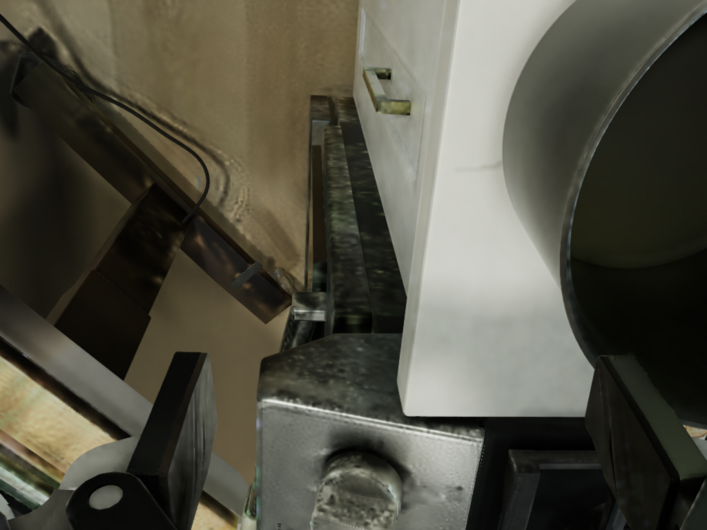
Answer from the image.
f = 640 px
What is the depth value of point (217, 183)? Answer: Maybe 124.8 cm.
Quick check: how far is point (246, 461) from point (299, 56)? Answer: I'd say 97.1 cm.
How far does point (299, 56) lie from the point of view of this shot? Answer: 114.9 cm from the camera.
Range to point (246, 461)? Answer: 157.5 cm from the camera.
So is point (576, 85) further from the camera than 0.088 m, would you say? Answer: Yep.
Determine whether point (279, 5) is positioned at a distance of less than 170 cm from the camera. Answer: Yep.
